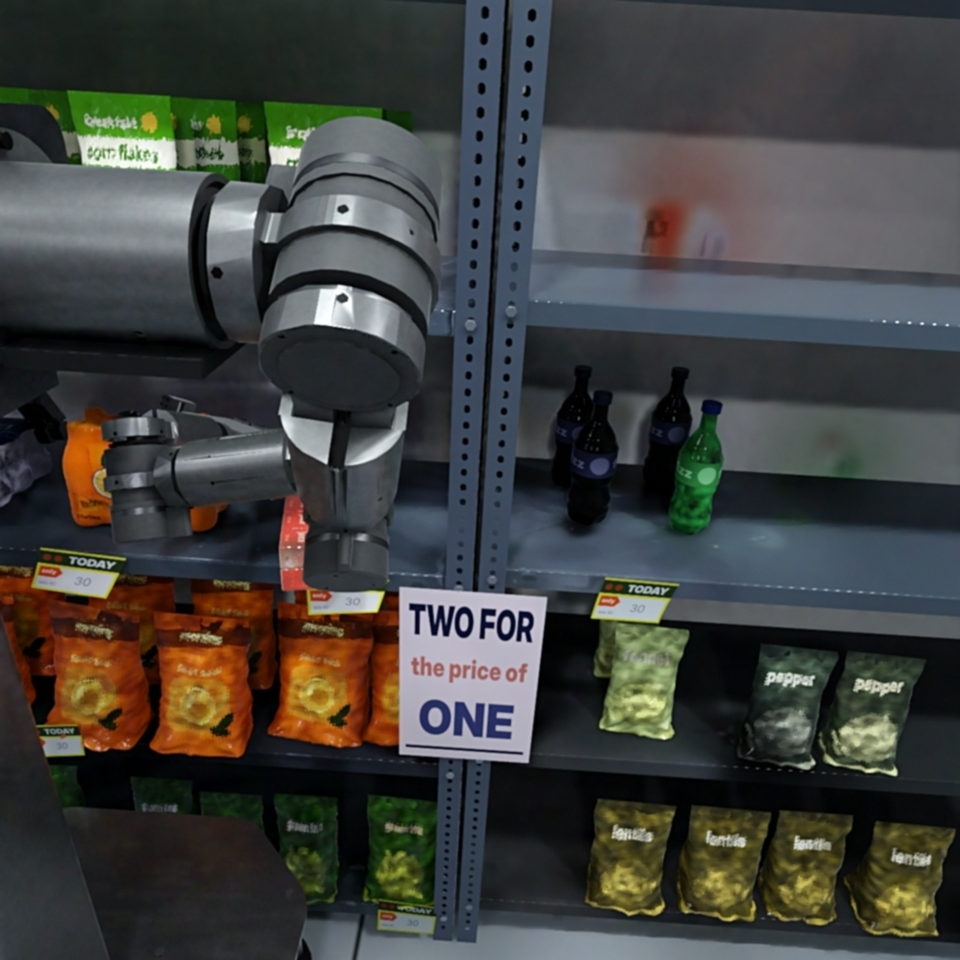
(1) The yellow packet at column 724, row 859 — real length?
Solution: 0.21 m
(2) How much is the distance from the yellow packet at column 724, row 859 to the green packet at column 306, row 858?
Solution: 0.78 m
